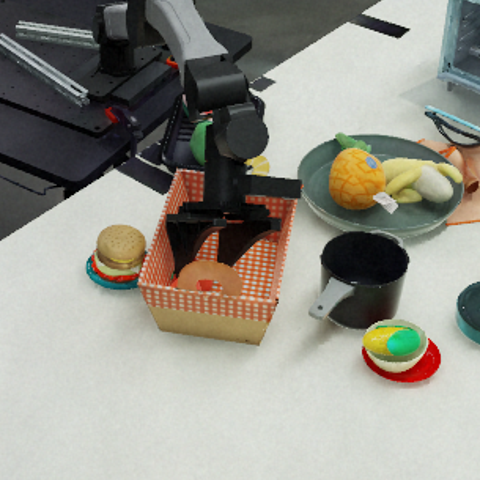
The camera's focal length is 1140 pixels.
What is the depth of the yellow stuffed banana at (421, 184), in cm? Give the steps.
Physical size ≈ 6.1 cm
Opposite edges: (421, 160), (421, 201)
Size in pixels = 201 - 160 = 41 px
Distance from the camera = focal length · physical size / size in pixels = 1140 · 6.1 / 41 = 169.6 cm
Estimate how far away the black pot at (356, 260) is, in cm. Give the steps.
Physical size ≈ 14.0 cm
Opposite edges: (348, 328), (371, 231)
Size in pixels = √((371 - 348)² + (328 - 231)²) = 100 px
Distance from the camera = focal length · physical size / size in pixels = 1140 · 14.0 / 100 = 159.6 cm
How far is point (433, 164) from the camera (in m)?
1.71
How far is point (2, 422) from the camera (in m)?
1.38
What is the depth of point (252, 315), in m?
1.44
